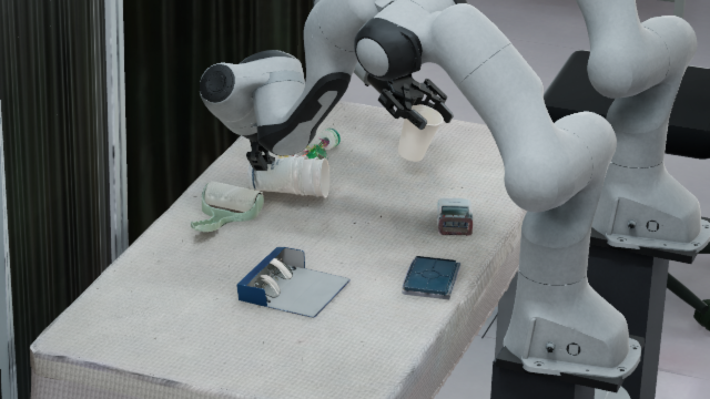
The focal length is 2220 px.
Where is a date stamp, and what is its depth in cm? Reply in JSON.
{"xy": [459, 216], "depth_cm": 404.8}
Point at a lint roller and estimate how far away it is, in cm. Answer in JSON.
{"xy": [239, 194], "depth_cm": 406.9}
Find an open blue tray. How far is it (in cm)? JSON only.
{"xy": [308, 289], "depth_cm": 380.9}
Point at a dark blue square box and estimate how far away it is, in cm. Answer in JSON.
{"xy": [419, 272], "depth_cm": 386.6}
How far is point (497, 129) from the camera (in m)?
3.47
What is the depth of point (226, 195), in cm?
407.6
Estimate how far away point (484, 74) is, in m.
3.46
